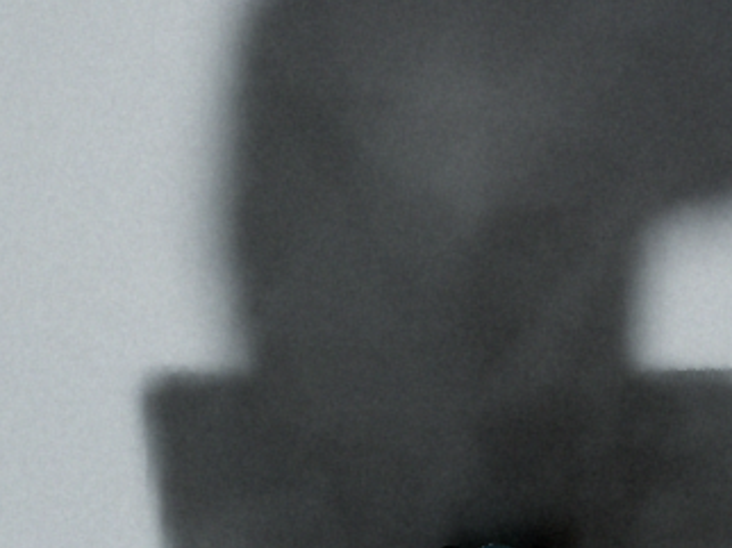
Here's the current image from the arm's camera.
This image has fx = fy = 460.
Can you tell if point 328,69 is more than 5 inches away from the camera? no
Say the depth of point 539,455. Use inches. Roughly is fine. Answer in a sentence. From where the picture was taken, point 539,455 is about 3 inches away.
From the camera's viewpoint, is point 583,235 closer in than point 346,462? yes
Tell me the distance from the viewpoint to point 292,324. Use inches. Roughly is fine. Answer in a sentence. The camera is separated from point 292,324 by 3 inches.
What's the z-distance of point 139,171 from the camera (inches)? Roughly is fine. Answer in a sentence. The camera is separated from point 139,171 by 3 inches.
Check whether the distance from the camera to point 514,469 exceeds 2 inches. yes
